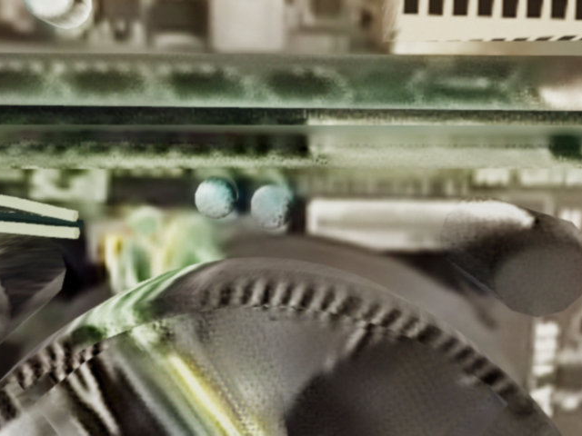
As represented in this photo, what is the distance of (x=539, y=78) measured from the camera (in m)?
0.09

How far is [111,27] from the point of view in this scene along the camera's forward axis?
0.307 feet

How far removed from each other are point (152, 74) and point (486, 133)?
0.167ft

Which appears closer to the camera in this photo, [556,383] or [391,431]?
[391,431]

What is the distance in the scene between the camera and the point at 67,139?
0.295 feet

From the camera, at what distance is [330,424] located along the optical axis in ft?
0.25

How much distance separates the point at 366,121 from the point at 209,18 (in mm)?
39

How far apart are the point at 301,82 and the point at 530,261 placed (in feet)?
0.13

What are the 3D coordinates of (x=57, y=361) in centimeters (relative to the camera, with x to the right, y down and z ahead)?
(-2.7, 1.7, 6.9)

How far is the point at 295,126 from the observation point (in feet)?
0.30

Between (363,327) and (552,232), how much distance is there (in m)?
0.03

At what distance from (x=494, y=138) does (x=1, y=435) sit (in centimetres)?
7.7

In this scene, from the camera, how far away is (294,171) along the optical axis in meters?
0.10

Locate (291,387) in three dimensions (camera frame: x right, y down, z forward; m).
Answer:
(0.000, 0.020, 0.073)

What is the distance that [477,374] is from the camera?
0.07 meters

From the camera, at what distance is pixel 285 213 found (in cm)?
9.2

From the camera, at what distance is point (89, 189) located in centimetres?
9.7

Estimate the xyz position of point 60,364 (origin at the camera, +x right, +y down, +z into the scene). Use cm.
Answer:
(-3.0, 1.9, 7.7)

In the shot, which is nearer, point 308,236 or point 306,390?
point 306,390

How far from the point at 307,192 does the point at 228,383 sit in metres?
0.04

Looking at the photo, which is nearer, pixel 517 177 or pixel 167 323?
pixel 167 323
